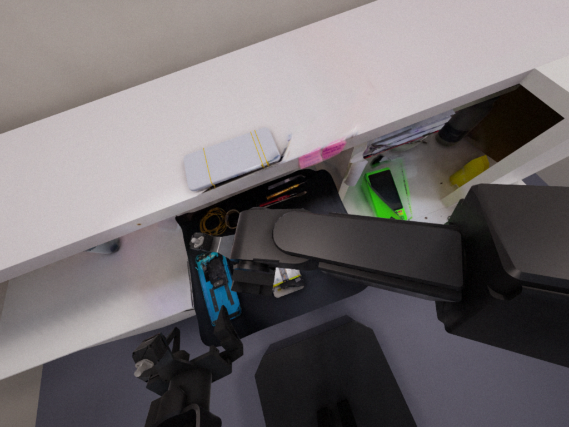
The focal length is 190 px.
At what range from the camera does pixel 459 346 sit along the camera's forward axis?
1.049m

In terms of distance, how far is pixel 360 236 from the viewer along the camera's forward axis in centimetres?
15.9

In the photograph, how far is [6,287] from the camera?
2.111 ft

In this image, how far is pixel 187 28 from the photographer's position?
40.9 cm

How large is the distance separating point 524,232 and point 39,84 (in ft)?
2.574

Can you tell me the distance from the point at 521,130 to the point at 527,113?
1.82 inches

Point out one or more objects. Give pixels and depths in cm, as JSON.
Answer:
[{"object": "pink sticky note", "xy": [305, 163], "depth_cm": 32.3}, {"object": "green card reader", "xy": [385, 185], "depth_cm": 57.5}, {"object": "black mat", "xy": [325, 201], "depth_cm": 47.2}, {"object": "curled white paper", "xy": [357, 161], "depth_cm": 41.8}]

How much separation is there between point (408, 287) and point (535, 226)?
7.9cm

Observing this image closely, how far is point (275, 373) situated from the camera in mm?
893

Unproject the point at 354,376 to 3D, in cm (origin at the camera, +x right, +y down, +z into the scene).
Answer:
(31.8, 73.8, 85.8)

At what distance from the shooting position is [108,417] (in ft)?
3.603

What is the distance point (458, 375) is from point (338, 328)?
2.371ft

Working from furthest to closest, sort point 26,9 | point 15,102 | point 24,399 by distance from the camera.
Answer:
point 24,399
point 15,102
point 26,9

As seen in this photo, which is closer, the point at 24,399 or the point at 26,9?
the point at 26,9

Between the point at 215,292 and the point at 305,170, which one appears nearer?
the point at 215,292

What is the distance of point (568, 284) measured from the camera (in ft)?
0.294

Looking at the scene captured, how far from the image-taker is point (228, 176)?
29.7cm

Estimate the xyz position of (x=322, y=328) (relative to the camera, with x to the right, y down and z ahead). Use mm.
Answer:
(200, 616, 1015)
